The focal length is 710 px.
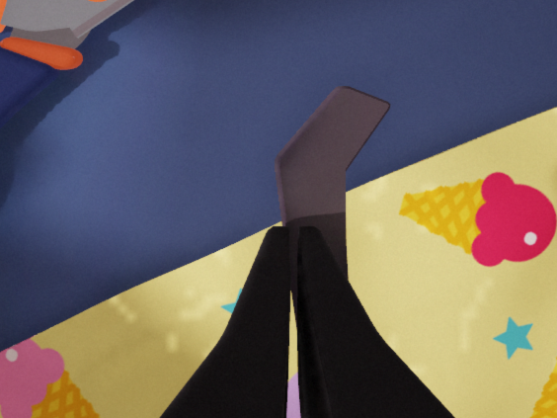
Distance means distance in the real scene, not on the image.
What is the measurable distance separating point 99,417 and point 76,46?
0.09 metres

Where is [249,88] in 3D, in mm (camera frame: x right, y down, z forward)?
(-7, -29, 171)

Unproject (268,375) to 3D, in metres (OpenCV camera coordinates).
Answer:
(-0.001, 0.018, 0.076)

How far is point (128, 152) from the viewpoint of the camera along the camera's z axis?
0.17 m

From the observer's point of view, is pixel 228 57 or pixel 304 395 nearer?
pixel 304 395

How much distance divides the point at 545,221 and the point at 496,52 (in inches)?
1.67

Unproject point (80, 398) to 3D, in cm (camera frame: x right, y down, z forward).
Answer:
(-4.9, 4.7, 17.3)

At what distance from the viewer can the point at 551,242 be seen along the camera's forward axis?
0.17m

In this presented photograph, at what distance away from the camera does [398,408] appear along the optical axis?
0.234 ft

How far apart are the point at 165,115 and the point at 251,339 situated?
10.0cm

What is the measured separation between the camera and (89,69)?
17.0cm

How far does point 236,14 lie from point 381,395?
0.388ft

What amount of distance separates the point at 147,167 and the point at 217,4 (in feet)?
0.14

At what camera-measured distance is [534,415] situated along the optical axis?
17.9 cm

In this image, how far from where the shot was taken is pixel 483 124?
17.4 centimetres

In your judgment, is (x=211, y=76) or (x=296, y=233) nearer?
(x=296, y=233)

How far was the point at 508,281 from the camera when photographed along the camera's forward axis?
0.17 meters

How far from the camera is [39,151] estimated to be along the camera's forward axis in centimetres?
17.2

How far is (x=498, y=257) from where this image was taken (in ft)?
0.56

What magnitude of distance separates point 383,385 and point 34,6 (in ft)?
0.41

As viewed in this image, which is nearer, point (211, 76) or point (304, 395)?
point (304, 395)
